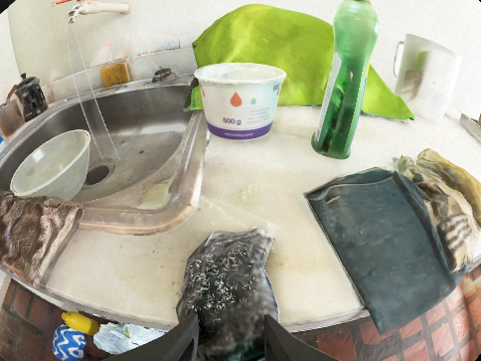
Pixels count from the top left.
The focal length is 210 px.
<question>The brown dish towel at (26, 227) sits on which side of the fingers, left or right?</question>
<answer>Left.</answer>
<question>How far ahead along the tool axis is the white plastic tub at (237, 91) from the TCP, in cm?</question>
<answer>Roughly 12.7 centimetres.</answer>
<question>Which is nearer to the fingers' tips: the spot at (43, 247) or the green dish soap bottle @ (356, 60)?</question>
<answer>The spot at (43, 247).</answer>
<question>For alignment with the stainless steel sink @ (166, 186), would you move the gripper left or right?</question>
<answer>Left.</answer>
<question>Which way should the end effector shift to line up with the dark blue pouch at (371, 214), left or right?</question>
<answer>Right.</answer>
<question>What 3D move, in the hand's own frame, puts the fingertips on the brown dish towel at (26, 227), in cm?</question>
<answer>Left by 23.8 centimetres / up by 2.0 centimetres / forward by 5.1 centimetres.</answer>
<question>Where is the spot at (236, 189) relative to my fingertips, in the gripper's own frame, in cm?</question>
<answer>Right by 0.3 centimetres / up by 6.2 centimetres / forward by 10.9 centimetres.</answer>
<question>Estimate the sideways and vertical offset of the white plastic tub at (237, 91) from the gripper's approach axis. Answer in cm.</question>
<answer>Right by 0.4 centimetres / up by 16.6 centimetres.</answer>
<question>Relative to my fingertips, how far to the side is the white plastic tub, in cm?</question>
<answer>Right by 0.4 centimetres.</answer>
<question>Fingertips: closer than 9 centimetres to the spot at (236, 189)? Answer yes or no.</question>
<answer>No.</answer>
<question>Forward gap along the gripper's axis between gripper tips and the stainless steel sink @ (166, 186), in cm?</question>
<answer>Roughly 11.8 centimetres.</answer>
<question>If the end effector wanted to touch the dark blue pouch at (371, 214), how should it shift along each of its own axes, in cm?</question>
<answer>Right by 12.5 centimetres / up by 4.3 centimetres / forward by 6.6 centimetres.</answer>
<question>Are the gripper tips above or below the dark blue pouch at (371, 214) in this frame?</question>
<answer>Below.</answer>
